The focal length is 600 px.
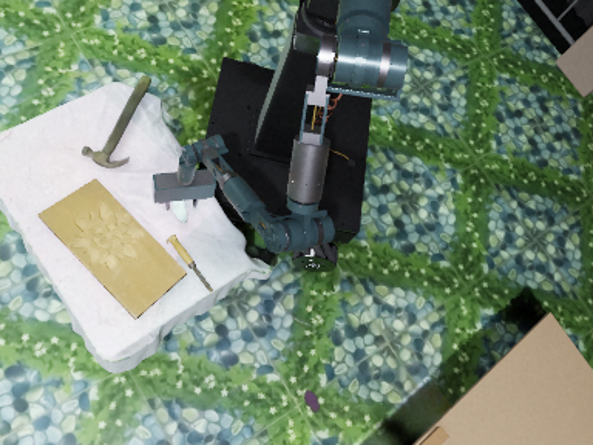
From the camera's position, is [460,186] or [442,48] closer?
[460,186]

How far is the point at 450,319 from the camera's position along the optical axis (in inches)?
87.84

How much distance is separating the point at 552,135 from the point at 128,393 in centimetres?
207.7

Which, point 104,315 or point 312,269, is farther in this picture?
point 312,269

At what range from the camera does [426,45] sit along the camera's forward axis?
2701 millimetres

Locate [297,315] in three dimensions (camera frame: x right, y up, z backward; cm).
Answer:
(0.3, -32.7, -209.3)

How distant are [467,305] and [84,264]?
4.663ft

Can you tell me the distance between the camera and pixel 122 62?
2.294 m

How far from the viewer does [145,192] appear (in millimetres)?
1633

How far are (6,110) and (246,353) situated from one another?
119.6 cm

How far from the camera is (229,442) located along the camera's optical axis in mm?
1889

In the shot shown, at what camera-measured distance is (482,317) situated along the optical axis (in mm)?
2266

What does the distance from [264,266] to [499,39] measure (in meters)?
1.857

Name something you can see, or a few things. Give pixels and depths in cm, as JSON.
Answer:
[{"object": "carved wooden board", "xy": [102, 220], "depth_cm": 155.6}, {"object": "chisel", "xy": [173, 238], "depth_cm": 157.8}]

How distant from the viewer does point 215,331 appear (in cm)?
200.6

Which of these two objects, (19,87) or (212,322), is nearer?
(212,322)

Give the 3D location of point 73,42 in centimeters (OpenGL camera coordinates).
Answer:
(-84.7, 68.3, -227.4)

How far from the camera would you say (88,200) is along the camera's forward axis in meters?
1.566
